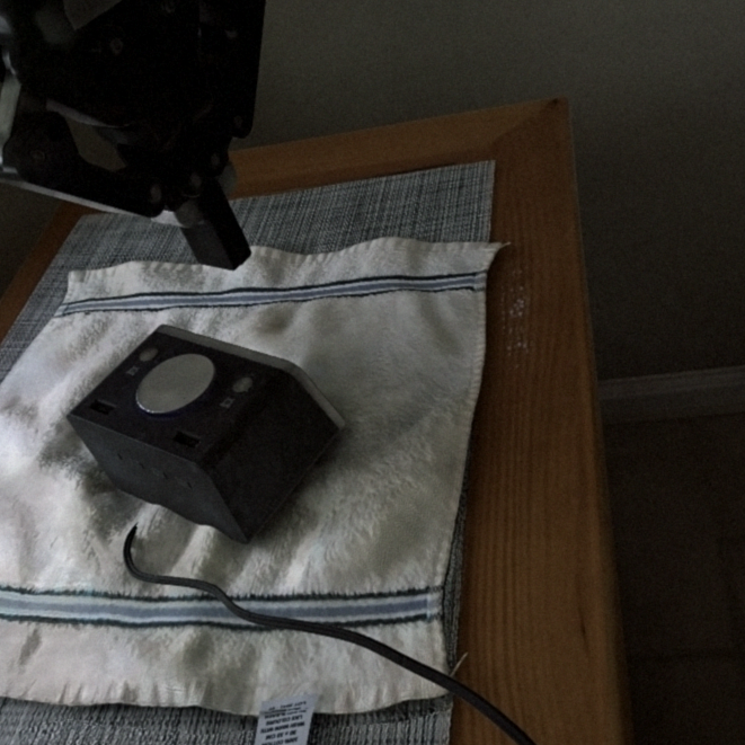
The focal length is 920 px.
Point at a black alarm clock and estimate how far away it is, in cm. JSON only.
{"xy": [188, 423], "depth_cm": 42.0}
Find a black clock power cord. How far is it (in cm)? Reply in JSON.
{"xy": [431, 674], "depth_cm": 27.7}
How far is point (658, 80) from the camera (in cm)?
98.2
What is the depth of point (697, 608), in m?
1.061
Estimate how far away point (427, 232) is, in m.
0.612
